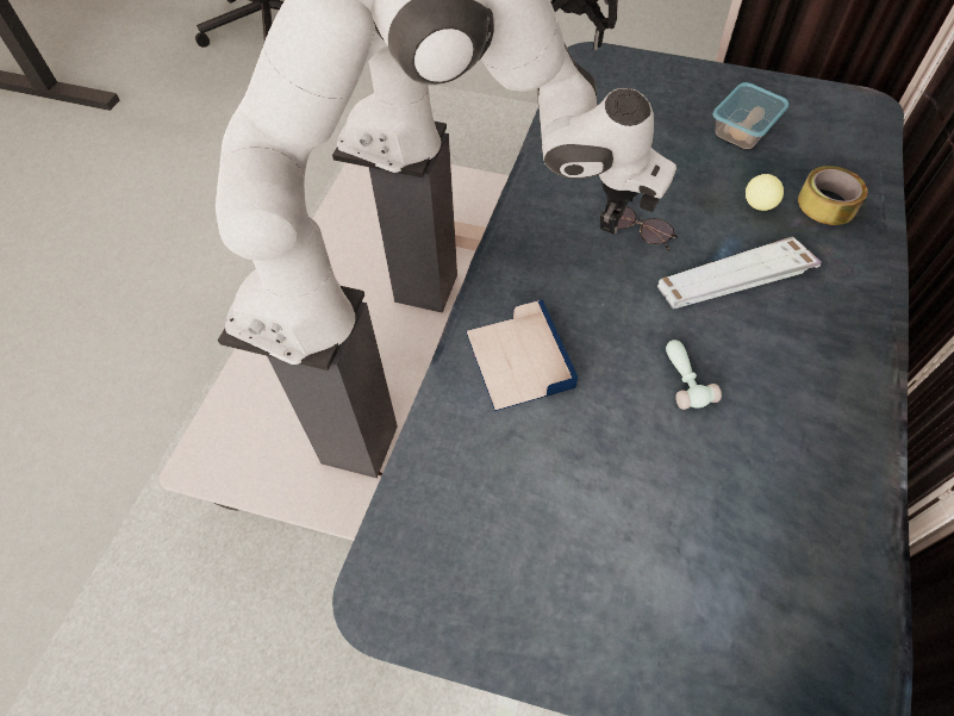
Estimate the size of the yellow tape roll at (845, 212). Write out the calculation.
Real size: about 12.9 cm
Opposite edges: (819, 222), (846, 169)
Size in the image = sqrt((846 - 819)^2 + (222 - 169)^2) = 59 px
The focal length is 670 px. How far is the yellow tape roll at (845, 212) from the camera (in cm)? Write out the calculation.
Distance from the camera = focal length * real size / size in the image = 670 * 12.9 / 59 = 146.5 cm
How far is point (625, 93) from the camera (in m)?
1.021
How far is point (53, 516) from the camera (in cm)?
175.6
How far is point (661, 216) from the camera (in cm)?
137.6
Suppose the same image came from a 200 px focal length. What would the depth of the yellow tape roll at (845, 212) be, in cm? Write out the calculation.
Distance from the camera = focal length * real size / size in the image = 200 * 12.9 / 59 = 43.7 cm
